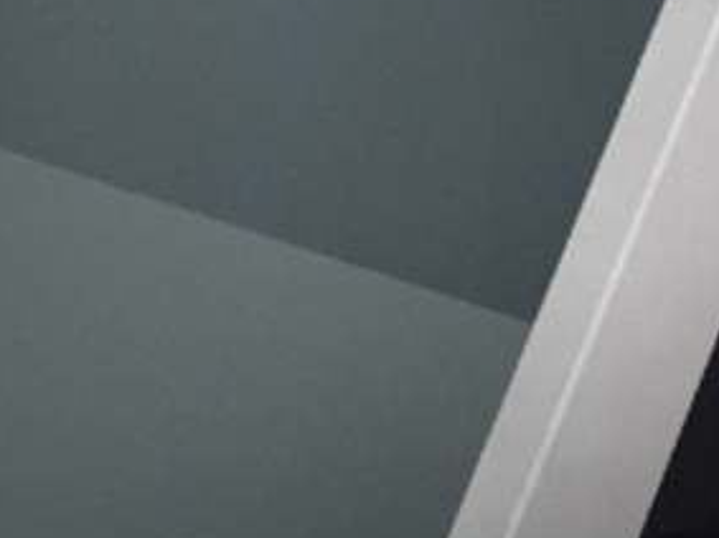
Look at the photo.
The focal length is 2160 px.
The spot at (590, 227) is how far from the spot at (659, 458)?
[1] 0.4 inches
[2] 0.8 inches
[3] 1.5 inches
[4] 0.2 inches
[3]
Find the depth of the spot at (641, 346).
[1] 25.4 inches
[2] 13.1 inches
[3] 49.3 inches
[2]
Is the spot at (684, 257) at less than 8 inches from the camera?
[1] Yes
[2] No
[2]
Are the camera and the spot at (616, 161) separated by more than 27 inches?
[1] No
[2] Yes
[1]
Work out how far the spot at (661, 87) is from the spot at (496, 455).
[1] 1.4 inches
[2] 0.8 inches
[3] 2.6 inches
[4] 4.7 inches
[3]
